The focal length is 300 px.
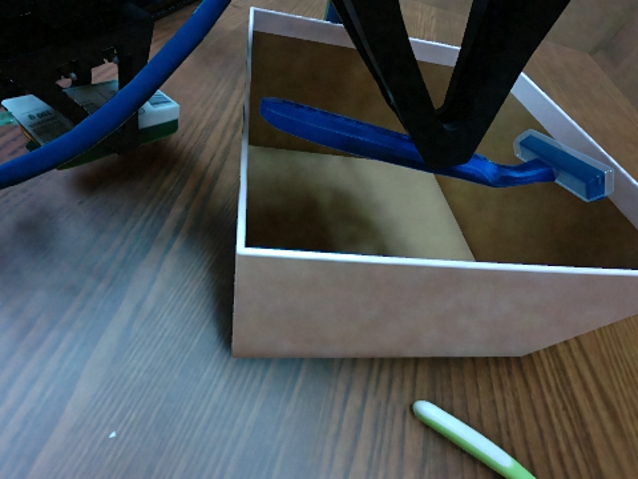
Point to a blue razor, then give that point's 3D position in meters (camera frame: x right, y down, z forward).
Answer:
(552, 156), at (0.083, -0.030, 0.118)

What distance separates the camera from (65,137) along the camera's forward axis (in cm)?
7.4

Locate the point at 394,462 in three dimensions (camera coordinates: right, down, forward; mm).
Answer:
(35, 109, 153)

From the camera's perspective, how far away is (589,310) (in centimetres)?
14.4

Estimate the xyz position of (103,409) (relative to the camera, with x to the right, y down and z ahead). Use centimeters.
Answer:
(-10.0, 7.8, 13.1)

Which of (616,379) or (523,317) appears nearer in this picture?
(523,317)

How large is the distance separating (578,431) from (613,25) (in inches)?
35.06

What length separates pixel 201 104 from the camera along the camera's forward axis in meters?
0.29

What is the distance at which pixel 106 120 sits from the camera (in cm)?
7.6

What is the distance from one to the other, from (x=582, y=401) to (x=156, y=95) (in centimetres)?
33.4

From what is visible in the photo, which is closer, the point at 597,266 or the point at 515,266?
the point at 515,266

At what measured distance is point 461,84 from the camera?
108 millimetres

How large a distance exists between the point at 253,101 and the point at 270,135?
32mm

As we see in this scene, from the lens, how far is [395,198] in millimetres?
269

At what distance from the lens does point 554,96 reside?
0.53 meters

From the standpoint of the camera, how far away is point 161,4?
365 mm

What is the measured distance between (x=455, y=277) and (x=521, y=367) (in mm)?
147

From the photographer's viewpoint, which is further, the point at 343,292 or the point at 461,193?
the point at 461,193
